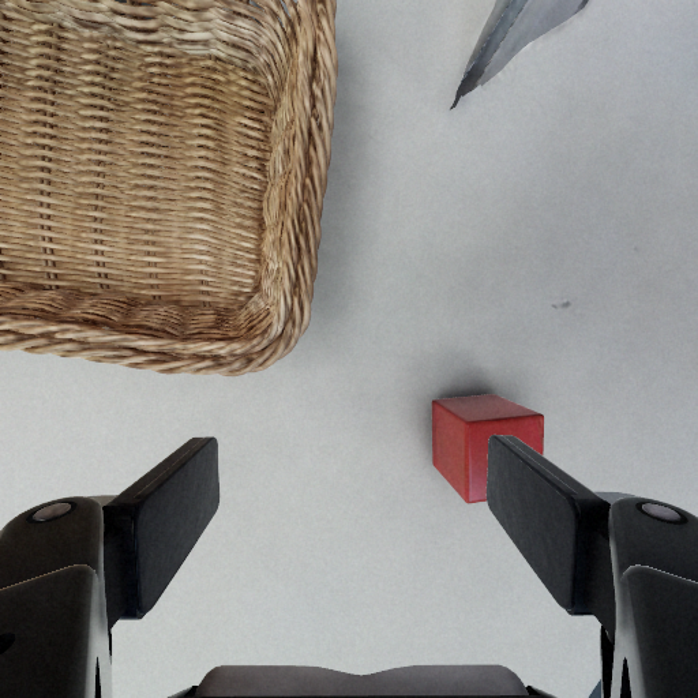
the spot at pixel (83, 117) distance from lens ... 16.8 centimetres
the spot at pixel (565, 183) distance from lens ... 22.9 centimetres
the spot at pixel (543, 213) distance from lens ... 23.0 centimetres
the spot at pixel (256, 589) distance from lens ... 22.9 centimetres
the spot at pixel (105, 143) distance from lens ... 17.1 centimetres
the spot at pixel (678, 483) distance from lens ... 27.6 centimetres
